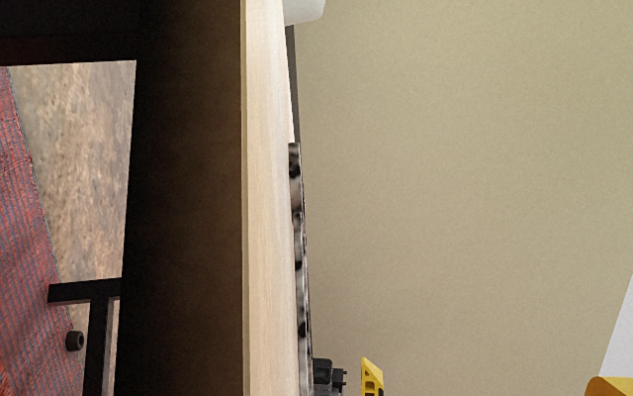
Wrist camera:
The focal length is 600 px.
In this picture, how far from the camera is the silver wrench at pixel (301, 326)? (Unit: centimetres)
About 27.4 cm
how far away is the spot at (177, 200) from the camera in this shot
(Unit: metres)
About 0.095 m
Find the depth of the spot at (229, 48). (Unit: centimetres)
About 10.5 cm
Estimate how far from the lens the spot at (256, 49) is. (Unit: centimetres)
About 12.9 cm
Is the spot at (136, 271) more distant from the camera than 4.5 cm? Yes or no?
Yes
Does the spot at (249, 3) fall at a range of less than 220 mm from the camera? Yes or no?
Yes
